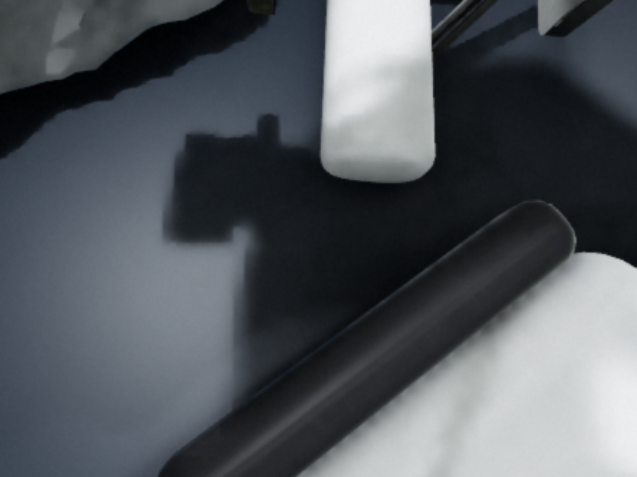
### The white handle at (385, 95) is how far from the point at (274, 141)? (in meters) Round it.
About 0.05 meters, straight-line.

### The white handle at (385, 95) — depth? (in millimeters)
The depth is 203 millimeters.

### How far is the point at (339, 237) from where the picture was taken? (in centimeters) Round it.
The point at (339, 237) sits about 22 centimeters away.

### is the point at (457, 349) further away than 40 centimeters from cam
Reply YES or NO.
NO

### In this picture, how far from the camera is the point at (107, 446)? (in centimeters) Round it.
Around 20 centimeters.

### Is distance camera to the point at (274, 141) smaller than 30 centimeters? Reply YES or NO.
YES

